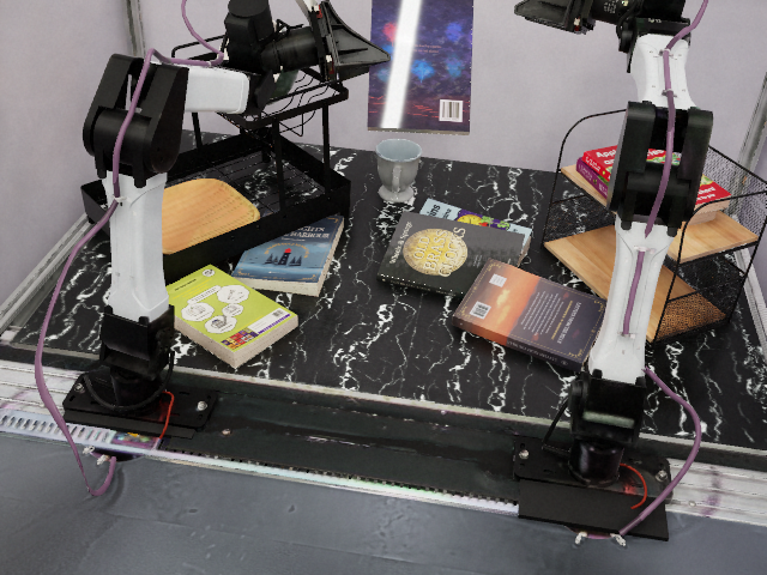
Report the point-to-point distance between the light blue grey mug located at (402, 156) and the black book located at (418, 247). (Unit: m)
Roughly 0.27 m

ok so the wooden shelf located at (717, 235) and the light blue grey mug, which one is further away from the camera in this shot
The light blue grey mug

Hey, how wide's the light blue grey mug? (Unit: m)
Roughly 0.07 m

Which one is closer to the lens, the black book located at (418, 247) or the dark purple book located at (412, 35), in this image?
The dark purple book

